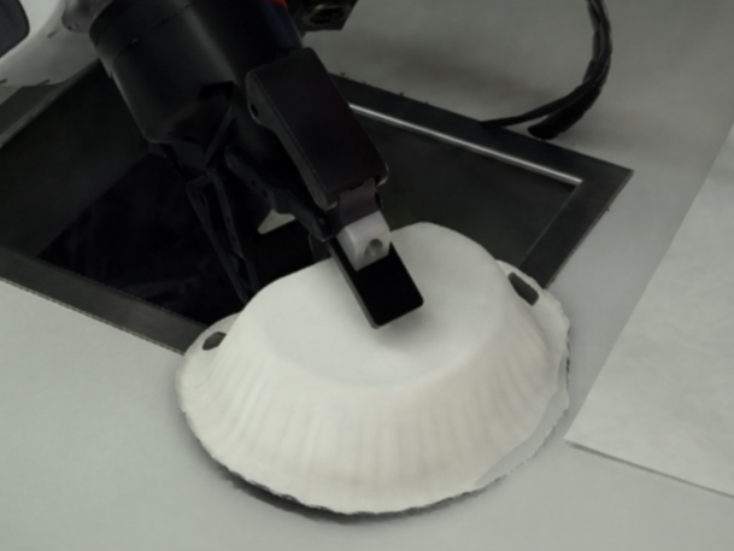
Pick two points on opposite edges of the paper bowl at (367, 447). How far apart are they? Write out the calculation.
Physical span ≈ 15.8 cm
Edge pixels: (211, 455), (561, 307)
Apparent span = √((561 − 211)² + (455 − 307)²) = 380 px
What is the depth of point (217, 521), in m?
0.637
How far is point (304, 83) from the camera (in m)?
0.630
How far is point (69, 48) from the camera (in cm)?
72.0
